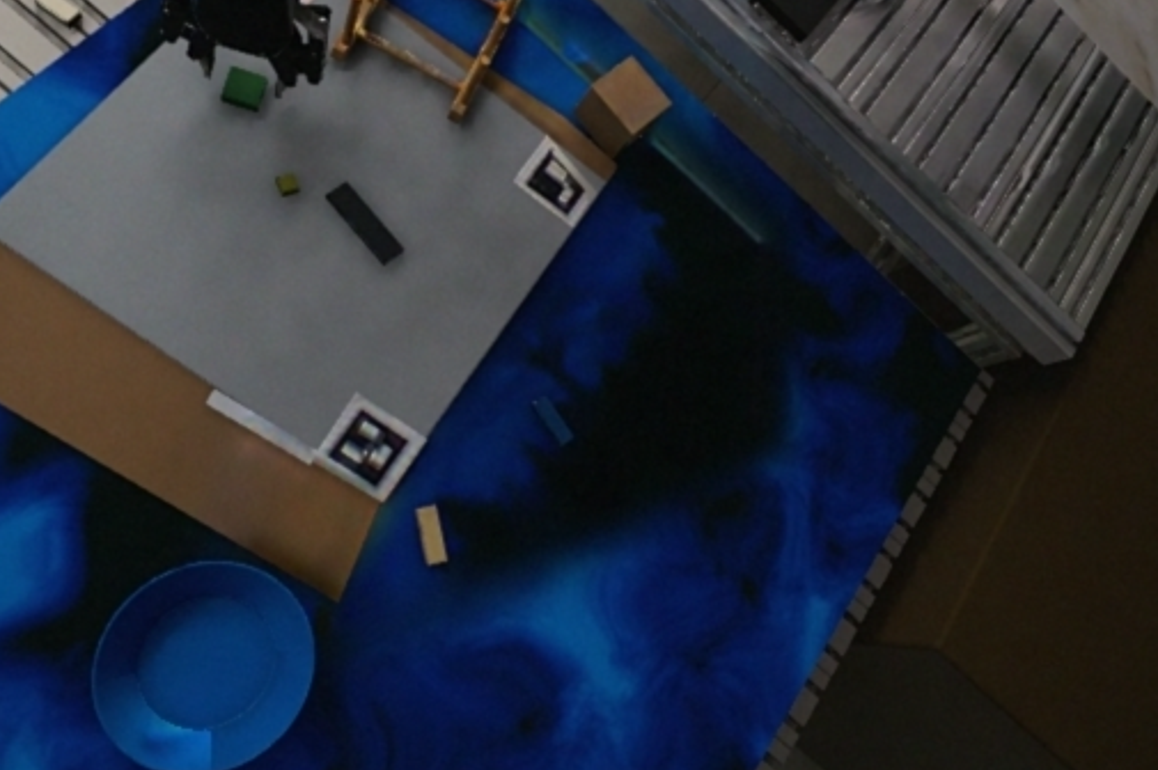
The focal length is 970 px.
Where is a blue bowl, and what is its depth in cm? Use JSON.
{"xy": [191, 695], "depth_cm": 73.8}
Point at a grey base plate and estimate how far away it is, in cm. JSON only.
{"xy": [319, 358], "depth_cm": 82.9}
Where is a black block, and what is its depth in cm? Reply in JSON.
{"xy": [349, 198], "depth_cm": 86.3}
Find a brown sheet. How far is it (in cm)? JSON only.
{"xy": [239, 477], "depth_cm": 78.7}
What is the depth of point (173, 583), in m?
0.721
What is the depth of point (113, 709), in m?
0.689
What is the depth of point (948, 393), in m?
1.080
